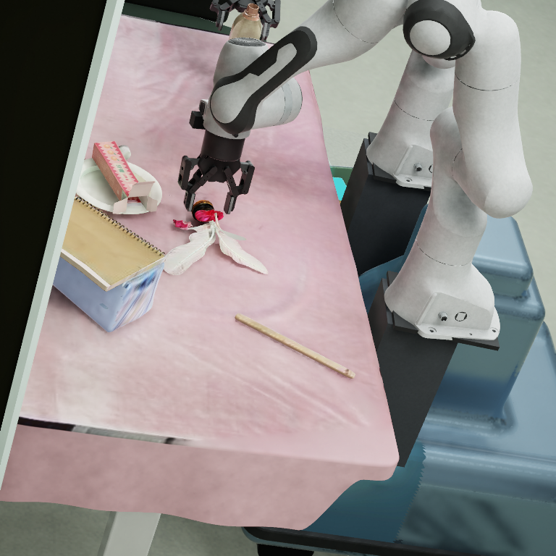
what depth is the brown spiral notebook at pixel 103,242 at
3.02 m.
Please tell me the depth of the red white feathered ornament at pixel 205,236 as seen from the camera.
3.26 m.
Determine the distance from the red white feathered ornament at pixel 205,236 to the surface at 472,499.
0.79 m.
Estimate the camera's range to the surface at 19,368.
2.43 m.
please estimate depth for the surface at 160,372
2.95 m.
